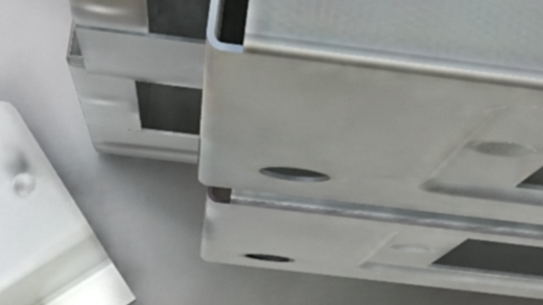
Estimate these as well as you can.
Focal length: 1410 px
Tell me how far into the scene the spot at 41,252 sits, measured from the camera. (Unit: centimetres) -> 35.9 centimetres, roughly.
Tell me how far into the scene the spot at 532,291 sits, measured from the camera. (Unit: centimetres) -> 32.3 centimetres, roughly.
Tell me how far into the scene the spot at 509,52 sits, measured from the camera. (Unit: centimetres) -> 15.3 centimetres, roughly.
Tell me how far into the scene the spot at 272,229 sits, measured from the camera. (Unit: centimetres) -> 26.9 centimetres, roughly.
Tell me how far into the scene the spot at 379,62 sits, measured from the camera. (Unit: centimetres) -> 15.3 centimetres, roughly.
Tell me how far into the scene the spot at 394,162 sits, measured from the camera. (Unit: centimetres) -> 20.3 centimetres, roughly.
